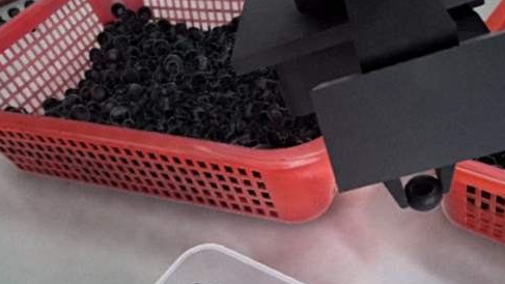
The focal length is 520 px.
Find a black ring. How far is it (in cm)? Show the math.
Pixel: (422, 194)
Edge pixels: (417, 175), (429, 212)
Size in the image = √((429 - 417)² + (212 - 175)²) = 39 px
Physical size ≈ 1.8 cm
Distance from the camera = focal length × physical size / size in the image = 520 × 1.8 / 39 = 24.0 cm
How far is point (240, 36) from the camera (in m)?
0.183
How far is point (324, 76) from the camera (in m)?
0.173
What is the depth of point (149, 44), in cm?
55.4
